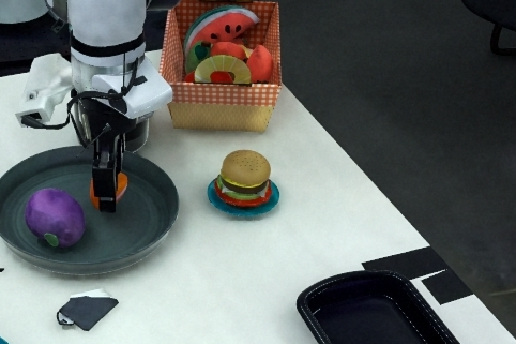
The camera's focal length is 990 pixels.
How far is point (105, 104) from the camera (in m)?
1.192
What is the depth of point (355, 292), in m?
1.211
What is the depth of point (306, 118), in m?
1.533
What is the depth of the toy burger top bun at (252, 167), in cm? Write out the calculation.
Actual size ≈ 6.6 cm
Edge pixels: (221, 167), (270, 167)
Apparent size = 270 − 221 = 49 px
Depth = focal length × actual size / apparent size = 990 × 6.6 / 49 = 133.3 cm
